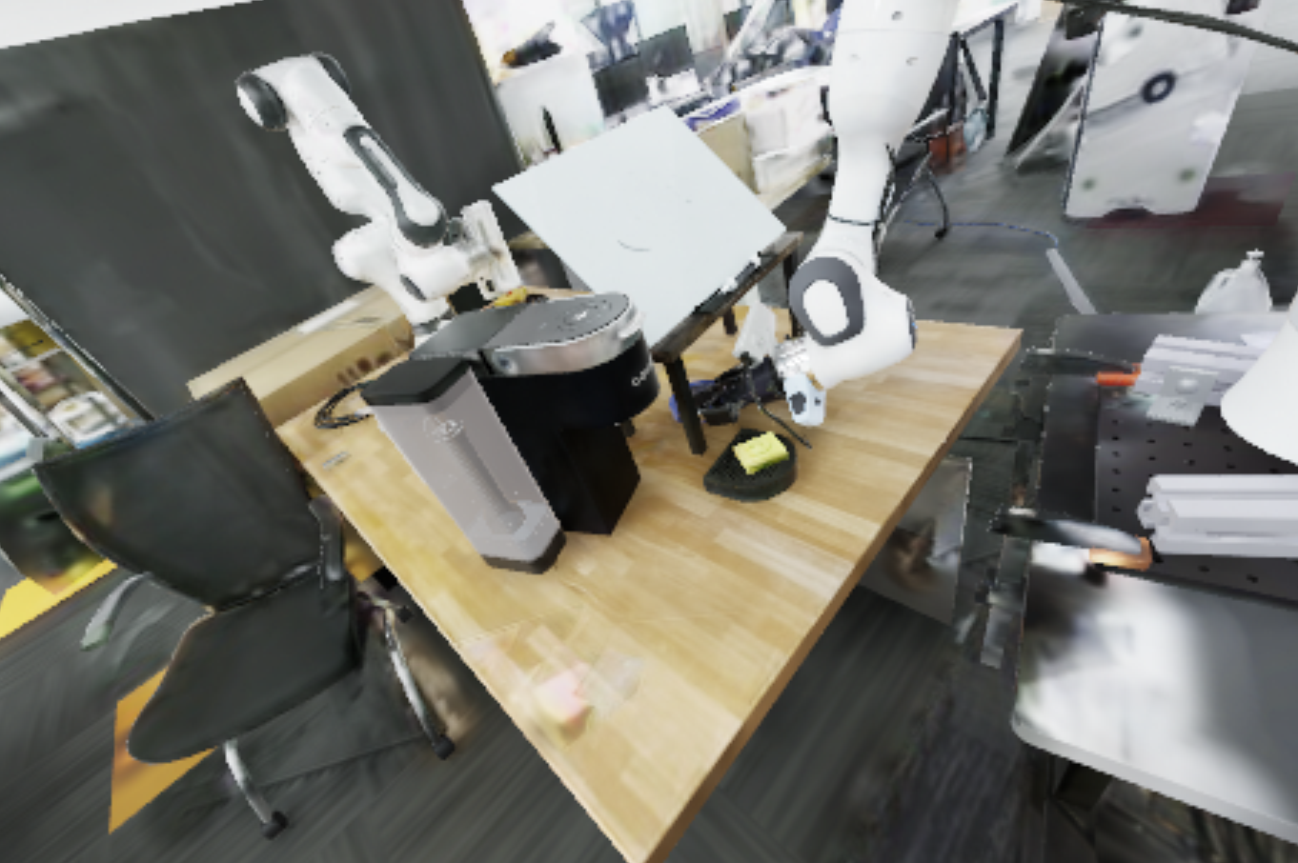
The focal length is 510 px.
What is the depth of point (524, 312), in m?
0.63
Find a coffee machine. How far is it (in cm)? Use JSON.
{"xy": [544, 375], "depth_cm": 56.0}
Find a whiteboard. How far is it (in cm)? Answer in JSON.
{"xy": [661, 235], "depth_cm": 76.8}
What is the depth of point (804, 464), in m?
0.73
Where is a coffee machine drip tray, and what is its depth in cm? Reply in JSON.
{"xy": [727, 475], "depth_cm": 71.2}
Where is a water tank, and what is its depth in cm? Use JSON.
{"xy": [484, 464], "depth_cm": 59.9}
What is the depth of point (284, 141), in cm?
180.9
